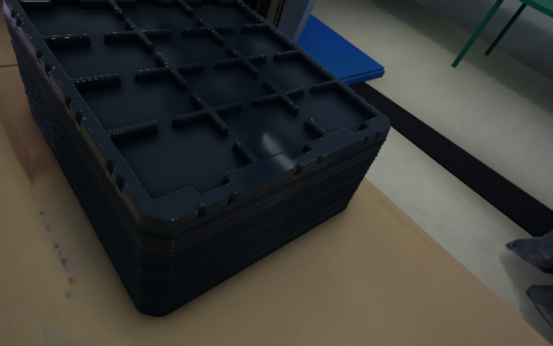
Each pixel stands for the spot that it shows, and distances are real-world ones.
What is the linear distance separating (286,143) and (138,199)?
0.174 meters

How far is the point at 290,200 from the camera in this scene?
0.384 metres

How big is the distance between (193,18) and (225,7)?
8.8 centimetres

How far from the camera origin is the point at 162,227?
0.869 feet

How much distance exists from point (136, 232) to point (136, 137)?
96mm

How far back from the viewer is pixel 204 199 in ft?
0.936

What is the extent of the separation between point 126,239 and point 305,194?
19.2 cm

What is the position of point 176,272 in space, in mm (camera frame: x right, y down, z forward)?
(-92, 91, 319)

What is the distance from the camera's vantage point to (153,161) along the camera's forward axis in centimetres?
31.4

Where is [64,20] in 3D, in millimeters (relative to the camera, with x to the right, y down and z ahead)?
(-261, -187, 427)

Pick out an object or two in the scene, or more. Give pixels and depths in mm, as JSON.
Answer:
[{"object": "empty dark trays", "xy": [129, 251], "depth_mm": 313}]

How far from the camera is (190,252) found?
0.308m

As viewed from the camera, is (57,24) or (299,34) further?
(299,34)

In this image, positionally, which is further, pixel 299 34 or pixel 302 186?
pixel 299 34

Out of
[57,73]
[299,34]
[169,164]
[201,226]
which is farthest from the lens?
[299,34]

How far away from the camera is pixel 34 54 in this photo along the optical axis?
363 mm

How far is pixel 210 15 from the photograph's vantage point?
55.4cm

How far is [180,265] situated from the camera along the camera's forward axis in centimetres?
31.6
